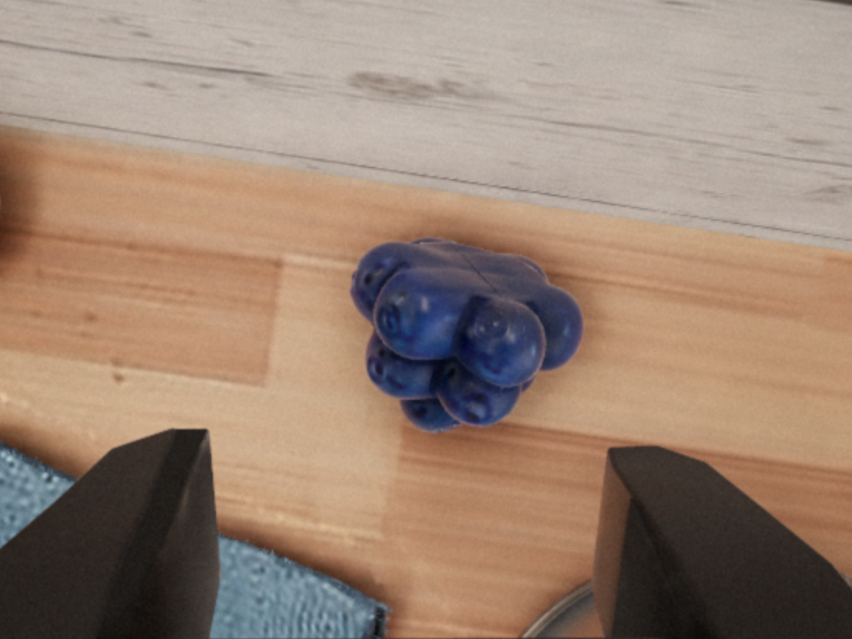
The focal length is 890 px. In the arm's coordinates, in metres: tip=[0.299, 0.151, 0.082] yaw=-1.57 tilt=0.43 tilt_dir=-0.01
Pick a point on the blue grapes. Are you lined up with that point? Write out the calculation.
Blue grapes: at (473, 349)
Spot straight below the gripper: (408, 449)
Gap right in the image ≈ 0.012 m
Gap up in the image ≈ 0.022 m
Image right, in the arm's axes = (cos(yaw), sin(yaw)) = (cos(-1.57), sin(-1.57)) = (0.001, -1.000)
Image up, in the arm's axes = (-sin(yaw), cos(yaw)) = (1.000, 0.001)
Move = gap right × image right + gap up × image up = 0.012 × (0.001, -1.000) + 0.022 × (1.000, 0.001) = (0.022, -0.012) m
Goal = tip + move = (0.299, 0.151) + (0.022, -0.012) = (0.321, 0.139) m
Length of the move = √(0.022² + (-0.012)²) = 0.025 m
Lined up (within 0.02 m)? 0.025 ≥ 0.02, so no
